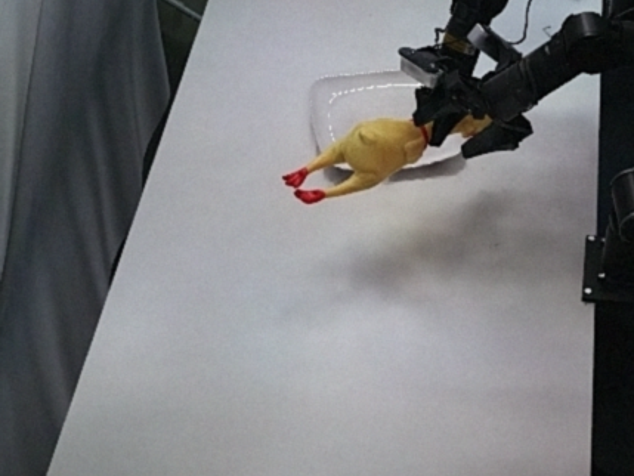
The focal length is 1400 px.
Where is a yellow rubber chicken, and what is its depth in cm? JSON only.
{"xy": [383, 141], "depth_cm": 197.2}
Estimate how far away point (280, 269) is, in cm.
203.3
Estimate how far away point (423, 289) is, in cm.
201.6
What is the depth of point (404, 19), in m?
2.473
